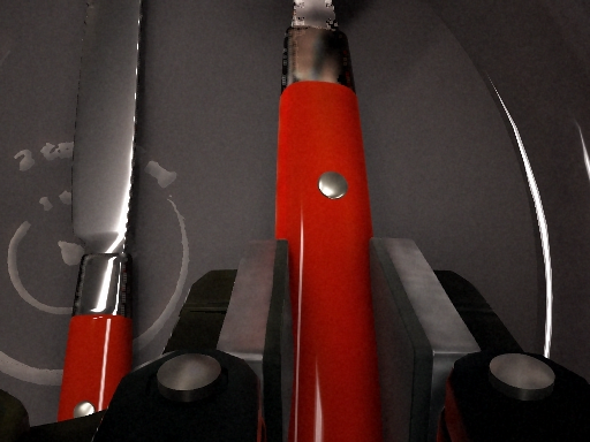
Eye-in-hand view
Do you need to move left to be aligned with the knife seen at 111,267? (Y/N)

Y

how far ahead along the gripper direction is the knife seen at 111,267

0.039 m

